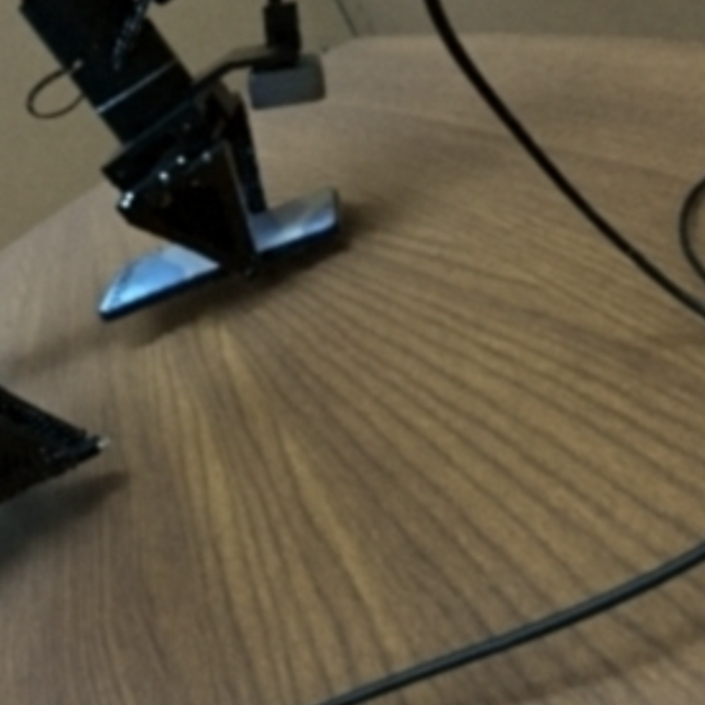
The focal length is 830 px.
### Depth-wise, which is further back, the spot at pixel (547, 49) or the spot at pixel (549, 93)? Format: JSON
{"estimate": "spot at pixel (547, 49)"}

### Is the phone at (152, 278) less than 100 centimeters out from the lens? Format: JSON
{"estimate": true}

### Straight-line distance, the spot at pixel (547, 49) to the phone at (152, 278), in centimetres? Format: JSON
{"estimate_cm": 39.5}

